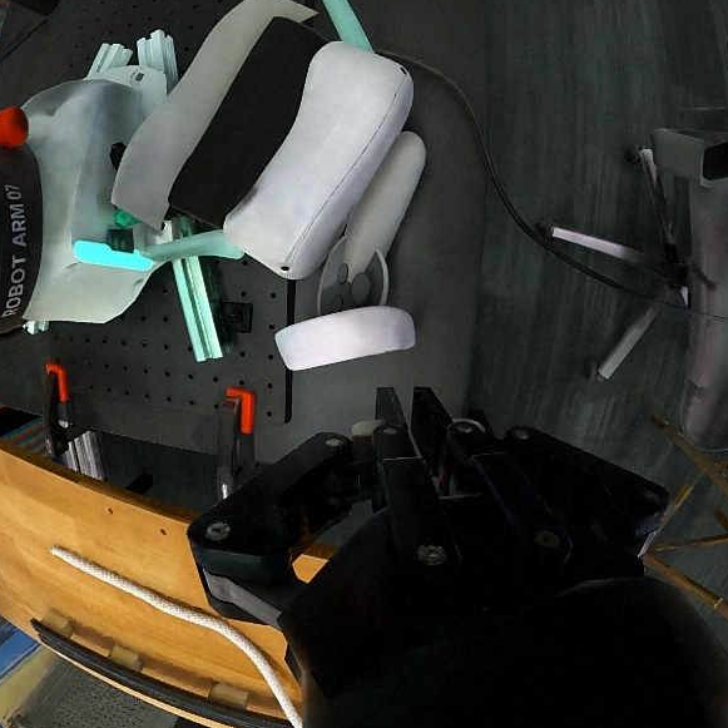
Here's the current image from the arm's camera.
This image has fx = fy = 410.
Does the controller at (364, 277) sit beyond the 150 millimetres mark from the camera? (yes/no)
yes

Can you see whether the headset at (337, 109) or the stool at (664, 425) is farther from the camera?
the stool

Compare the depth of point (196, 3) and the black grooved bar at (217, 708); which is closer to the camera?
point (196, 3)

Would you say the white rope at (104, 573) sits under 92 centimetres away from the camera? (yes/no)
yes

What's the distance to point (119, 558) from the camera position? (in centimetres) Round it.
43 centimetres

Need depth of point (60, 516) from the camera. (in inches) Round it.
17 inches

